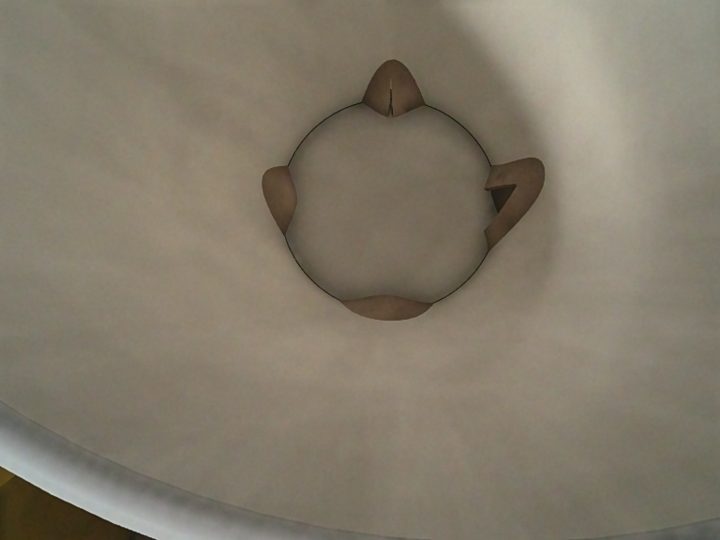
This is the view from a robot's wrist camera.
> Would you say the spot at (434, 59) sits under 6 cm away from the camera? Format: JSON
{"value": false}
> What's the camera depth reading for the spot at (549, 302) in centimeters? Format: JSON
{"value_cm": 6.4}
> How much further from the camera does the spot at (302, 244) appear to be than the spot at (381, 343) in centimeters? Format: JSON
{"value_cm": 5.5}
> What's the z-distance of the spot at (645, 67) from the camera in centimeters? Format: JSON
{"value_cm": 6.7}
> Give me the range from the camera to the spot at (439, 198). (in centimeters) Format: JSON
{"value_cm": 12.3}
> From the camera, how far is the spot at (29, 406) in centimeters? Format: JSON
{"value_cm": 2.0}
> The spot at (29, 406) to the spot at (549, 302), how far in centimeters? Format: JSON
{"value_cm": 6.1}
